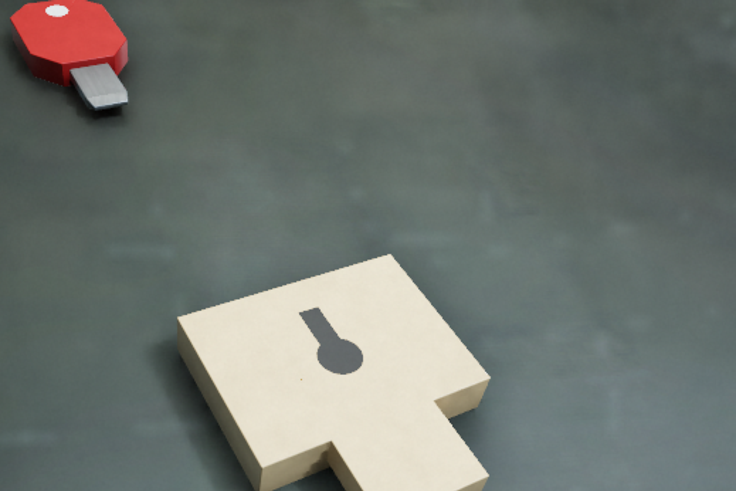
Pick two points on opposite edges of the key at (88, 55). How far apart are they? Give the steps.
Physical size ~ 2.8 cm
Edge pixels: (21, 55), (127, 55)
Size in pixels = 127 - 21 = 106 px
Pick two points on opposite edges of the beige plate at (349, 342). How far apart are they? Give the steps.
Physical size ~ 5.0 cm
Edge pixels: (232, 450), (463, 343)
Size in pixels = sqrt((463 - 232)**2 + (450 - 343)**2) = 255 px
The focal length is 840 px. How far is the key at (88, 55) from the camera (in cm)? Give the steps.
Distance = focal length * physical size / size in pixels = 840 * 2.8 / 106 = 22.2 cm
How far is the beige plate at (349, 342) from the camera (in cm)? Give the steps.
Distance = focal length * physical size / size in pixels = 840 * 5.0 / 255 = 16.5 cm
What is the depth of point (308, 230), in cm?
19.7
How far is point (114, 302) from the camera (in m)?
0.174
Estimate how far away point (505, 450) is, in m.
0.162
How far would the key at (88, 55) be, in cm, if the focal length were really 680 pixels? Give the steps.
Distance = focal length * physical size / size in pixels = 680 * 2.8 / 106 = 18.0 cm
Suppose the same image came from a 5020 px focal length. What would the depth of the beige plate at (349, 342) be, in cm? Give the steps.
Distance = focal length * physical size / size in pixels = 5020 * 5.0 / 255 = 98.4 cm
